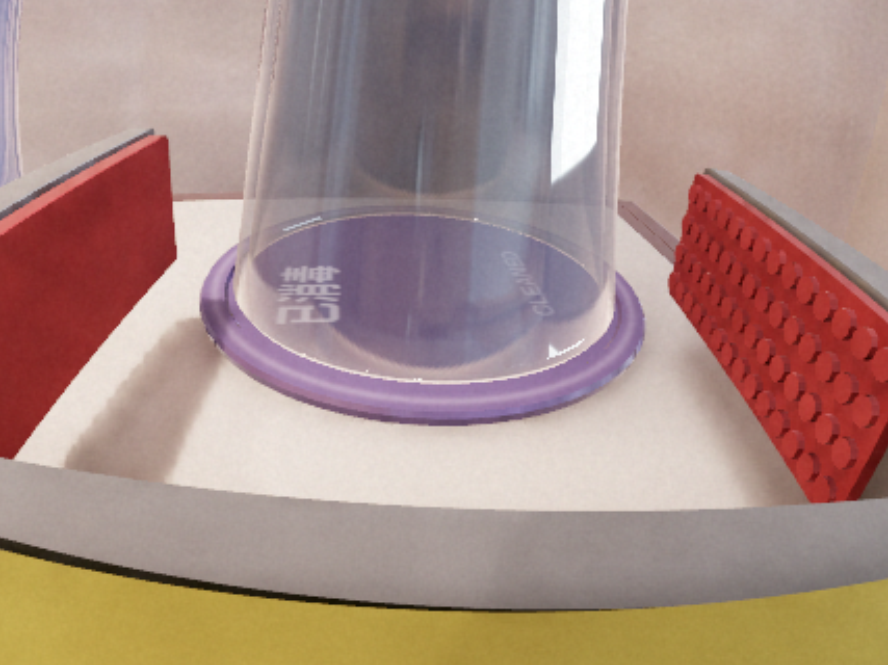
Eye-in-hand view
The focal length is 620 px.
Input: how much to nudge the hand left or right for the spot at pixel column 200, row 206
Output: Around 6.4 cm left.
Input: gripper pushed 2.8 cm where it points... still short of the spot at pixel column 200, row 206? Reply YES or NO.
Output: YES
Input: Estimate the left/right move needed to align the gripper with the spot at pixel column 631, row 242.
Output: 5.4 cm right, approximately.
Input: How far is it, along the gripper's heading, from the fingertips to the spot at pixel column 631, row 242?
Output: I'd say 4.7 cm.
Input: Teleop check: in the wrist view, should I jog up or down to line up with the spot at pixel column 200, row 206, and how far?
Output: 1.8 cm down in the tool frame.
